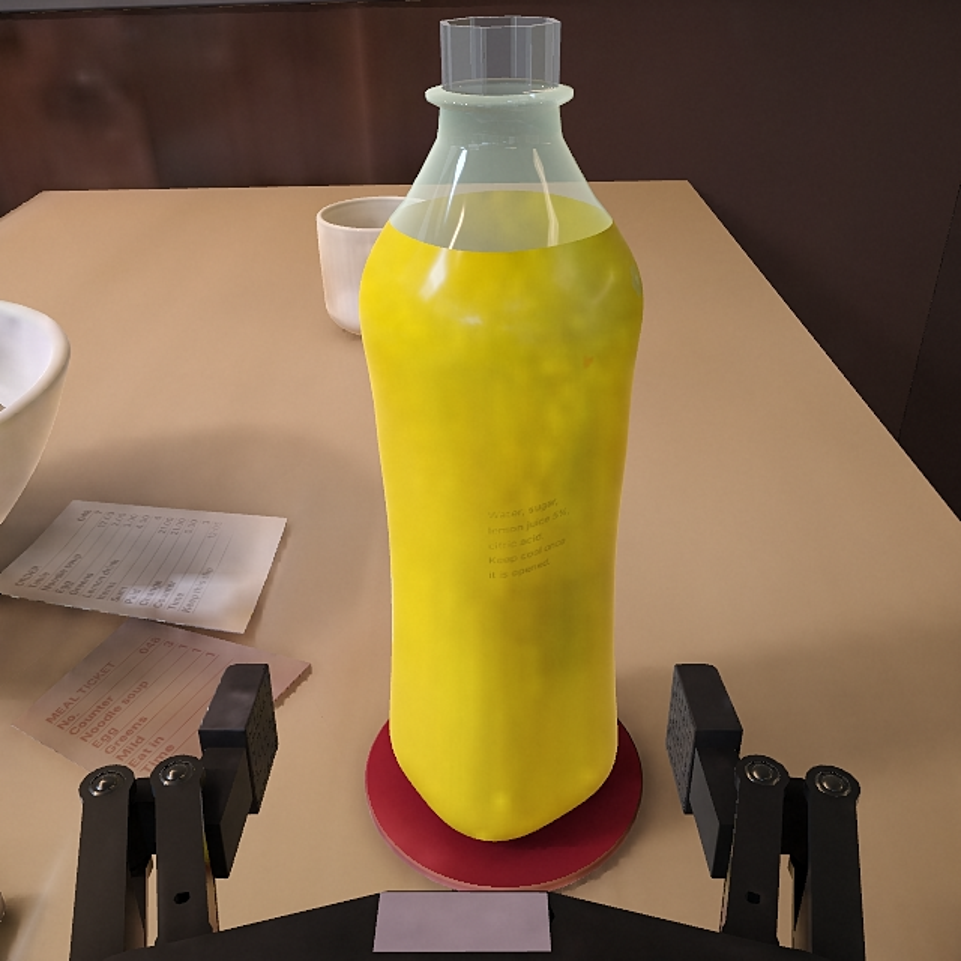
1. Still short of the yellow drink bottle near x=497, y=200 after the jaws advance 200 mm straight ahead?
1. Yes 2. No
2
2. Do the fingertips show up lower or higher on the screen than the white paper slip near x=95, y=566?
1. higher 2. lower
2
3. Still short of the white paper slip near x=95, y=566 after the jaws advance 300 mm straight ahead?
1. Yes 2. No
2
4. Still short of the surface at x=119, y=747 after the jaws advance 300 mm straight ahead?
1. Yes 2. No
2
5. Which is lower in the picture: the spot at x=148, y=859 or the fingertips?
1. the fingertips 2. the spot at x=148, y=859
2
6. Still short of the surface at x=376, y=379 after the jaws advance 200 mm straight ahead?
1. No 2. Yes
1
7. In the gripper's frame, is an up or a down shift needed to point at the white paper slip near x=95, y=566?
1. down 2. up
1
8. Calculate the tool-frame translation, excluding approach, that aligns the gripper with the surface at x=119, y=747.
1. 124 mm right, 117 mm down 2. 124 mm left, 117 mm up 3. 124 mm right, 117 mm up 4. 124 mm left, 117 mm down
4
